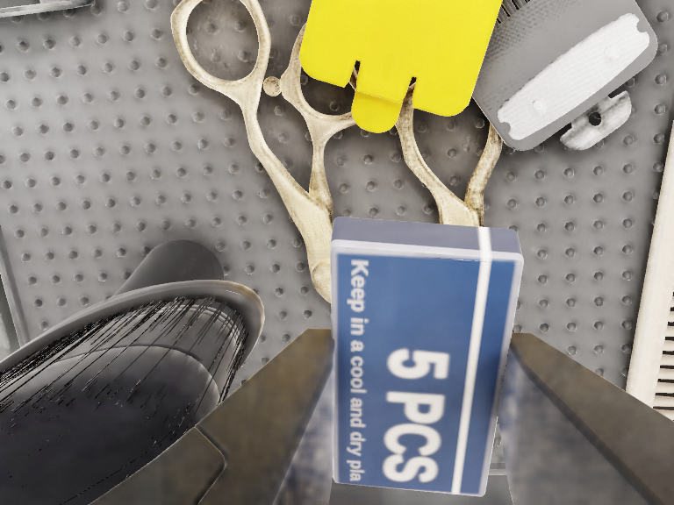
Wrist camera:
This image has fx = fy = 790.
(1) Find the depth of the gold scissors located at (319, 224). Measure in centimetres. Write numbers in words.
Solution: Twenty-three centimetres
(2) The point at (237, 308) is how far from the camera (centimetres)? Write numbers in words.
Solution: Sixteen centimetres
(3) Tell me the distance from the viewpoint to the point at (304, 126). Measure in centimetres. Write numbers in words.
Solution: Twenty-three centimetres
